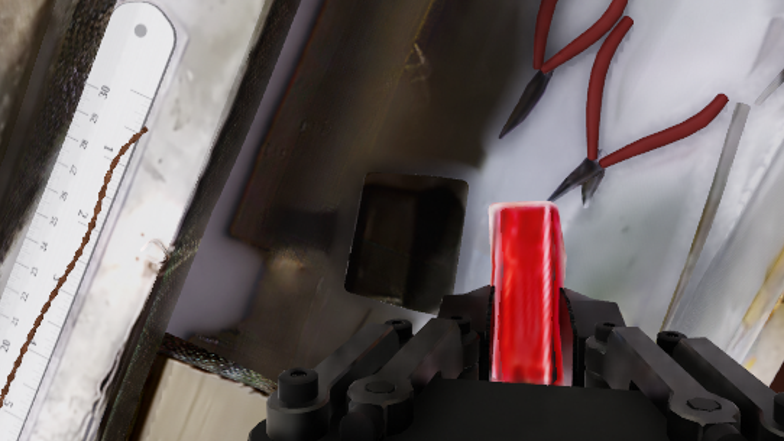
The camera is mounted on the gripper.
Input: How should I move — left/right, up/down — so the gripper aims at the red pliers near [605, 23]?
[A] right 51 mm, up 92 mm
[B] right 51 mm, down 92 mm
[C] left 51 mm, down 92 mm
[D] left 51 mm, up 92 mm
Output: [A] right 51 mm, up 92 mm
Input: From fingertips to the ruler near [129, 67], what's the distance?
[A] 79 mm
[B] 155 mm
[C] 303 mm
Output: [B] 155 mm
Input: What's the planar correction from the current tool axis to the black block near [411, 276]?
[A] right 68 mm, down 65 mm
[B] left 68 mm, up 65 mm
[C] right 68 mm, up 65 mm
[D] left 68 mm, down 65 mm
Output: [D] left 68 mm, down 65 mm
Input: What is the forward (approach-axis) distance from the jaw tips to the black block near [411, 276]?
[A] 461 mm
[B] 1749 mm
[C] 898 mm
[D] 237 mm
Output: [D] 237 mm
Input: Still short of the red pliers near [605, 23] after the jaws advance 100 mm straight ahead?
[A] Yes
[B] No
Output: [A] Yes
